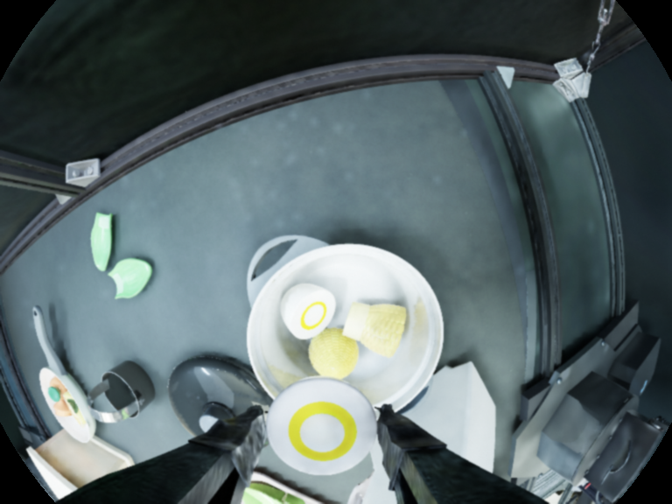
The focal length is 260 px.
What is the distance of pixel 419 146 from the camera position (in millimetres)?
198

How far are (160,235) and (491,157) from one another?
0.309 m

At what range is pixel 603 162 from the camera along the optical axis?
0.618ft

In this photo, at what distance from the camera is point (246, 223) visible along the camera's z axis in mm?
195

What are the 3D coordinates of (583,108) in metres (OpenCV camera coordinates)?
(0.318, -0.184, 0.186)

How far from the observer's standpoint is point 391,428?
0.063 meters

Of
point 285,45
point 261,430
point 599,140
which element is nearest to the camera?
point 261,430

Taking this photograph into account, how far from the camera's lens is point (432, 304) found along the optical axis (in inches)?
5.78

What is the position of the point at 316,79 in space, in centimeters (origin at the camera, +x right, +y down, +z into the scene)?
(-1.6, -14.2, 18.1)

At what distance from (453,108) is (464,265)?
0.145m

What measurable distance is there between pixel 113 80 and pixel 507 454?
21.62 inches

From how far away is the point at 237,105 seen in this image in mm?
173

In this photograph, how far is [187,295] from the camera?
0.638 ft

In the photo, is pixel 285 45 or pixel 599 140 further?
pixel 599 140

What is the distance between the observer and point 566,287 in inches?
8.26

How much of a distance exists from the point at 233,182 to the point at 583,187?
38.7 cm

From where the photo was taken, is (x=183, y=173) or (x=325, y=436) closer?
(x=325, y=436)
